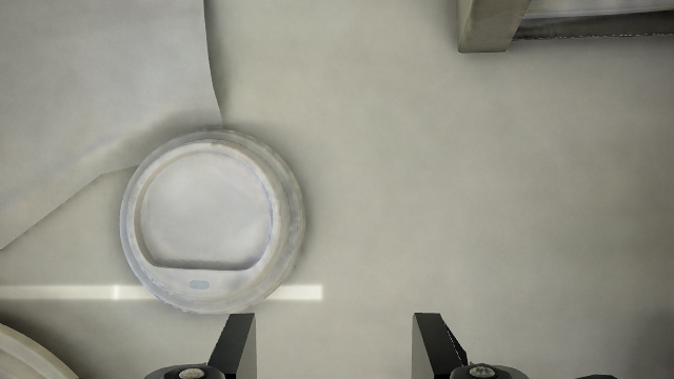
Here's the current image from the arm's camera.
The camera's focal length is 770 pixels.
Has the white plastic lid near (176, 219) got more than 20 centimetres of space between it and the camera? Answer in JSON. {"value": true}
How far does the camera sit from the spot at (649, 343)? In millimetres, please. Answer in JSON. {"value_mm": 357}
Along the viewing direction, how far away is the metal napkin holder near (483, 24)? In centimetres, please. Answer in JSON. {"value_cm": 33.8}
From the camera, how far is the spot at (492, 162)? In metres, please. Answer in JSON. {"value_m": 0.372}
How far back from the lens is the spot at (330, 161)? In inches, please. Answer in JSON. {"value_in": 14.9}
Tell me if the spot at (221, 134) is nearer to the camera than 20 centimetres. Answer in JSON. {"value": false}
